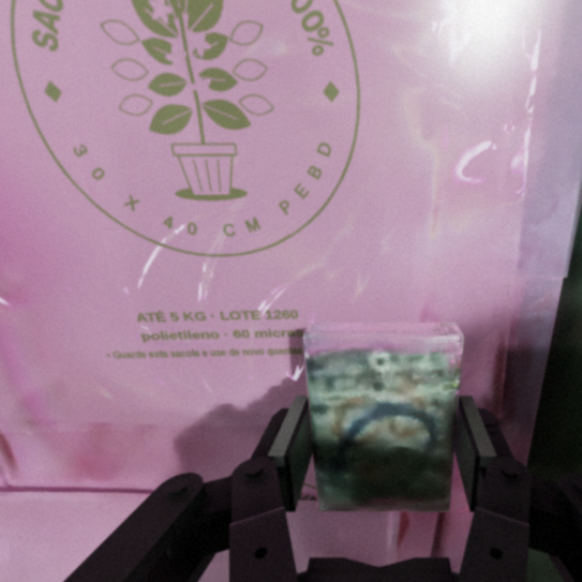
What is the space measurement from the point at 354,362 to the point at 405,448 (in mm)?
41

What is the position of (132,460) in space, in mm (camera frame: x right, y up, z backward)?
(-92, -115, -268)

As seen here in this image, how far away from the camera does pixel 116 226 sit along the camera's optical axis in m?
0.219

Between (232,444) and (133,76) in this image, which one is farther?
(232,444)

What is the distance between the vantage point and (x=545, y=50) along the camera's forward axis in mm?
144

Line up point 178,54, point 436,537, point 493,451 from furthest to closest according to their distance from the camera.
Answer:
point 436,537 > point 178,54 > point 493,451

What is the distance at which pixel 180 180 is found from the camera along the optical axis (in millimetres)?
204

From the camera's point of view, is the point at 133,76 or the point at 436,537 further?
the point at 436,537

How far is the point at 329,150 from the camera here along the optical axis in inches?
7.15

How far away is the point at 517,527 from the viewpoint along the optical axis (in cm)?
6.3

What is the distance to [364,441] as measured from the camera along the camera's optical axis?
0.422ft

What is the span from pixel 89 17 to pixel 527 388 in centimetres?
29.3

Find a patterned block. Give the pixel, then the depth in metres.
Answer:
(354,386), 0.124 metres

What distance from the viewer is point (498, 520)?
2.58 inches

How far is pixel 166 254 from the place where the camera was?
217mm

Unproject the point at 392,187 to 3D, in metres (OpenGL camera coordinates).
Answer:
(0.058, 0.053, -0.178)

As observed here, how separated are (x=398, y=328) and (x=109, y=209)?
16.5 centimetres

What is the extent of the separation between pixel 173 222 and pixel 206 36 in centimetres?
8.6
